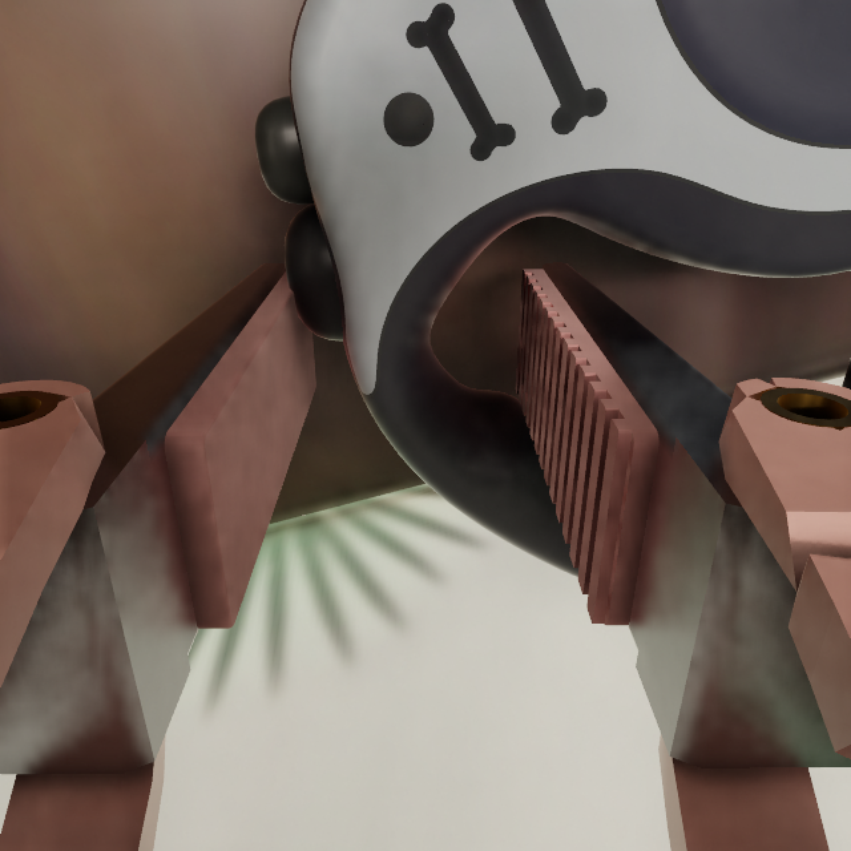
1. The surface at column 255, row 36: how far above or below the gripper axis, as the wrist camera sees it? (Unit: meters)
0.042 m up relative to the gripper axis.
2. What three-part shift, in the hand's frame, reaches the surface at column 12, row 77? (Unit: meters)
I'd say 0.064 m left, 0.036 m up and 0.022 m forward.
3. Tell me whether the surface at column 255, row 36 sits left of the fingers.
Yes
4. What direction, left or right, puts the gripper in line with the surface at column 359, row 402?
Left, I think.
